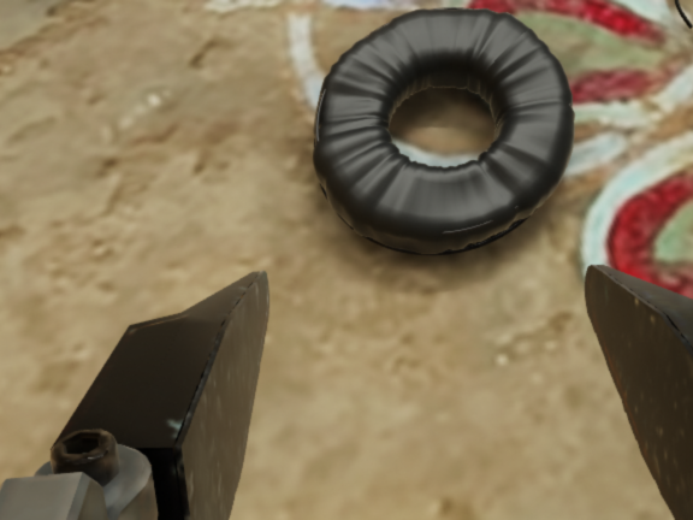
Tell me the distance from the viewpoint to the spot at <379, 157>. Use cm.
approximately 24.8 cm
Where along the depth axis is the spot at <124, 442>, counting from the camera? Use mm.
approximately 75 mm
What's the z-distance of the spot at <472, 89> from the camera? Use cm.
approximately 27.0 cm
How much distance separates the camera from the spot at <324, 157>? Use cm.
approximately 25.0 cm
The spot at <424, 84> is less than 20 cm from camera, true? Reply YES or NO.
NO
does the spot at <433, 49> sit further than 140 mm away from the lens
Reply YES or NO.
YES
